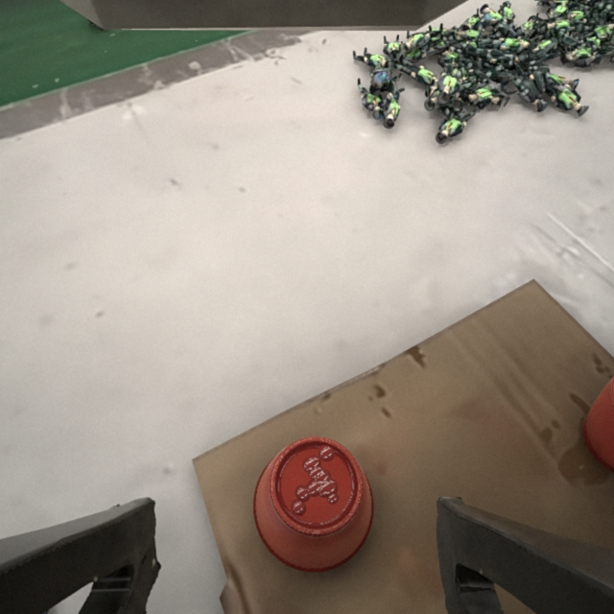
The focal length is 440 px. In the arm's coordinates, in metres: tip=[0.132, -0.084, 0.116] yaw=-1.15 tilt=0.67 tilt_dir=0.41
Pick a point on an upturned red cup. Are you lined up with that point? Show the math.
Upturned red cup: pixel (313, 528)
Spot straight below the gripper: (297, 538)
Gap right in the image ≈ 0.004 m
Gap up in the image ≈ 0.002 m
Image right, in the arm's axes = (cos(yaw), sin(yaw)) = (cos(-1.15), sin(-1.15)) = (0.408, -0.913)
Image up, in the arm's axes = (-sin(yaw), cos(yaw)) = (0.913, 0.408)
Move = gap right · image right + gap up · image up = 0.004 · (0.408, -0.913) + 0.002 · (0.913, 0.408) = (0.003, -0.003) m
Goal = tip + move = (0.132, -0.084) + (0.003, -0.003) = (0.135, -0.087) m
Length of the move = √(0.003² + (-0.003)²) = 0.004 m
Lined up (within 0.02 m)? 0.004 < 0.02, so yes
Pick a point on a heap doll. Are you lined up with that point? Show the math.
Heap doll: pixel (415, 72)
Spot straight below the gripper: (297, 538)
Gap right in the image ≈ 0.070 m
Gap up in the image ≈ 0.259 m
Image right, in the arm's axes = (cos(yaw), sin(yaw)) = (cos(-1.15), sin(-1.15)) = (0.408, -0.913)
Image up, in the arm's axes = (-sin(yaw), cos(yaw)) = (0.913, 0.408)
Move = gap right · image right + gap up · image up = 0.070 · (0.408, -0.913) + 0.259 · (0.913, 0.408) = (0.265, 0.042) m
Goal = tip + move = (0.132, -0.084) + (0.265, 0.042) = (0.397, -0.042) m
Length of the move = √(0.265² + 0.042²) = 0.268 m
Lined up (within 0.02 m)? 0.268 ≥ 0.02, so no
